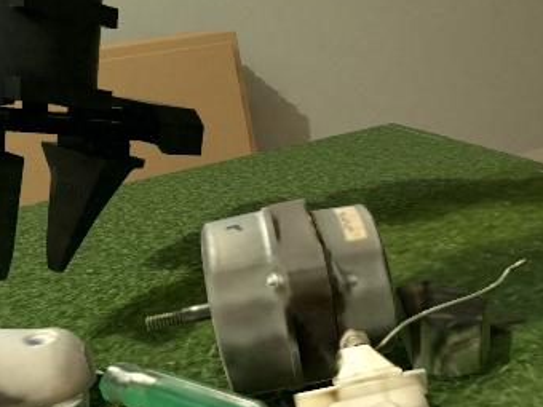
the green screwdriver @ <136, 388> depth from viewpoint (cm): 27.4
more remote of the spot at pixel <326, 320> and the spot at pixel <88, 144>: spot at pixel <88, 144>
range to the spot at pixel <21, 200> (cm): 183.3
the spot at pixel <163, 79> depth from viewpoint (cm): 188.0
